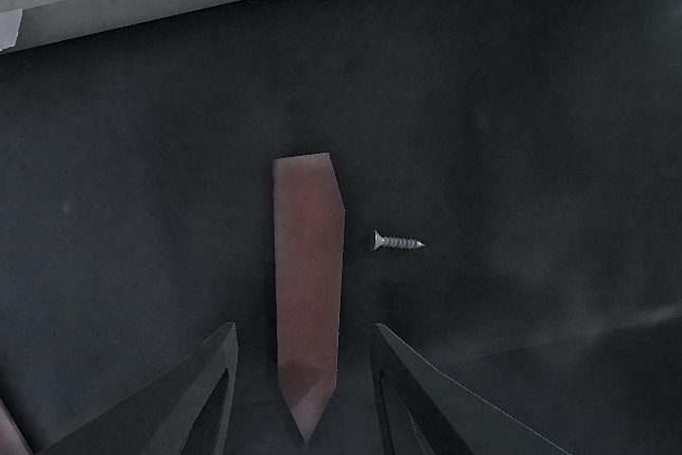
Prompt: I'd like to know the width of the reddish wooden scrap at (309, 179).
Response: About 2.4 cm.

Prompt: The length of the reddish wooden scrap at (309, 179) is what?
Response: About 10.5 cm.

